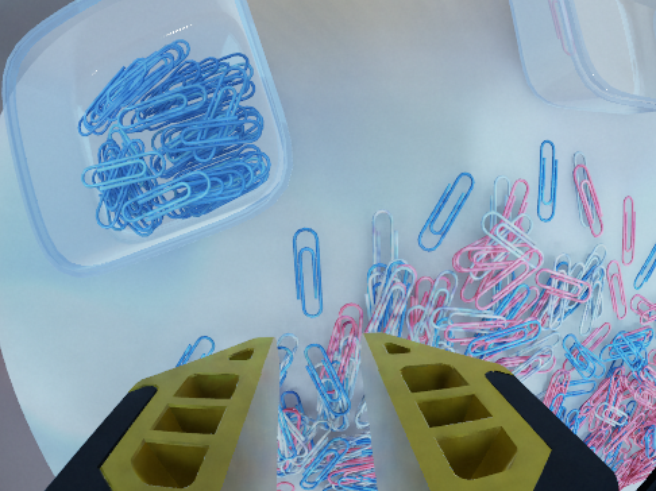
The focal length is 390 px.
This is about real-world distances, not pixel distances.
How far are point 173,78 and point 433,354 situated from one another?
0.365 ft

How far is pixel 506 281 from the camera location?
0.429ft

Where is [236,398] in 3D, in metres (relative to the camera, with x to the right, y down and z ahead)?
(-0.016, 0.028, 0.064)

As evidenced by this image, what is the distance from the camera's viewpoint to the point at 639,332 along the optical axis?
136 millimetres

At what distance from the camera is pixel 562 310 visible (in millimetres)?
131

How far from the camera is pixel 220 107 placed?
0.113m

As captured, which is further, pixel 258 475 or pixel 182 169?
pixel 182 169

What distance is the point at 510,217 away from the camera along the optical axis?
0.126 m

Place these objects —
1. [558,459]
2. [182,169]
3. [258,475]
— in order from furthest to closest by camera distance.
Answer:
[182,169], [258,475], [558,459]

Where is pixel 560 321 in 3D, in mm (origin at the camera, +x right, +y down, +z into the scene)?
(92, 30, 131)

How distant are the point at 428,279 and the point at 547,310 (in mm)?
53

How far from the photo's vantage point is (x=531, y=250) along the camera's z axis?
0.123m

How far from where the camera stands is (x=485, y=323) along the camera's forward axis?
12.8 centimetres

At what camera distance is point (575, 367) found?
0.136 metres

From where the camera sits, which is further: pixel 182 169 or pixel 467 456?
pixel 182 169

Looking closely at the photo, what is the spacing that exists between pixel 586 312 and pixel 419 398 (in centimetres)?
11.6

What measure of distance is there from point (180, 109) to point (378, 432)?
4.06 inches
